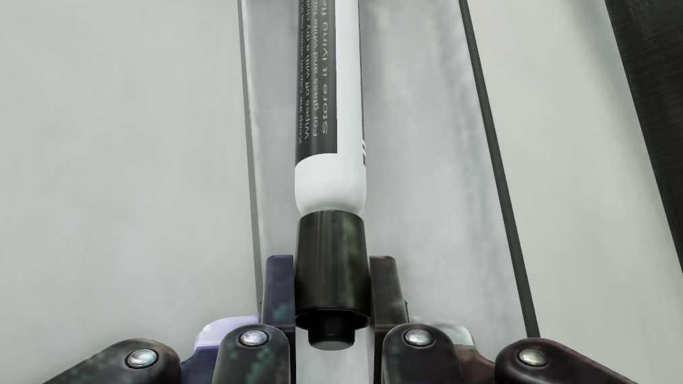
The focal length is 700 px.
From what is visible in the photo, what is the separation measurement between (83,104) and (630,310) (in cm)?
56.3

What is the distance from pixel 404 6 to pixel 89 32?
0.10 meters

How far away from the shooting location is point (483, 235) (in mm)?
178

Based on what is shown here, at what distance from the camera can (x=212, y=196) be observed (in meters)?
0.18

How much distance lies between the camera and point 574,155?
1.985 ft

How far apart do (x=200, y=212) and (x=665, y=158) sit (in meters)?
1.01

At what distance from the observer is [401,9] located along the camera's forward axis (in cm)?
21.6

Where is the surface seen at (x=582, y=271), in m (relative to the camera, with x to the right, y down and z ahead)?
(0.175, 0.058, 0.512)

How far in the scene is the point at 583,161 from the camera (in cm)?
62.9

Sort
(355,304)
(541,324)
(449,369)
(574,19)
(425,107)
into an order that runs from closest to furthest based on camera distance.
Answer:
(449,369)
(355,304)
(425,107)
(541,324)
(574,19)

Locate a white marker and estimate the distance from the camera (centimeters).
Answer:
(323, 155), 16.0 centimeters

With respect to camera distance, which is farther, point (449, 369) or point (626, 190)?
point (626, 190)

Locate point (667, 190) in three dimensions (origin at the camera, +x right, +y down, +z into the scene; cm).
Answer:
(47.4, -0.2, 102.7)

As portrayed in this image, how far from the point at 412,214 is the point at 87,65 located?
0.09m

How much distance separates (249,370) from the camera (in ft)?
0.36

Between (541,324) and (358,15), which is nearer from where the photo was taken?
(358,15)

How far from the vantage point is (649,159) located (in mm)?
1053

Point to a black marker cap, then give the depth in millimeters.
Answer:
(323,256), 148 millimeters

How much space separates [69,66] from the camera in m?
0.15
